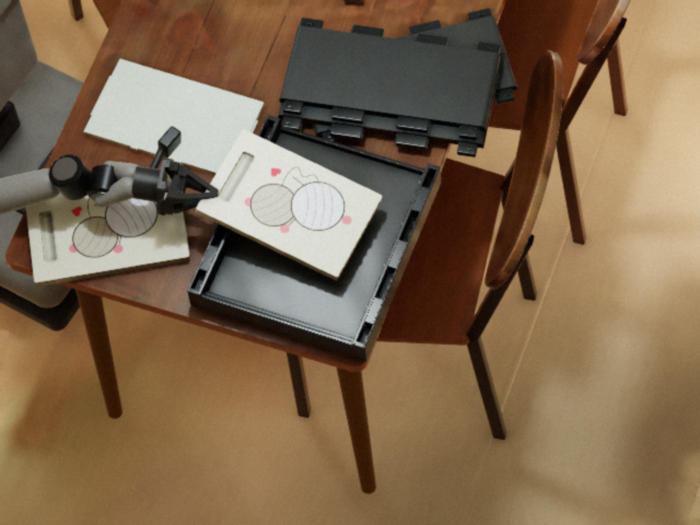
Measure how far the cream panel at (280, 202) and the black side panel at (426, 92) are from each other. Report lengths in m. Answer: 0.35 m
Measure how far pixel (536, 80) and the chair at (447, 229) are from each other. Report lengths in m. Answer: 0.40 m
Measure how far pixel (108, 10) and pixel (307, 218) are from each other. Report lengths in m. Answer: 0.90 m
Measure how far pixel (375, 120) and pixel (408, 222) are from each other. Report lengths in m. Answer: 0.22 m
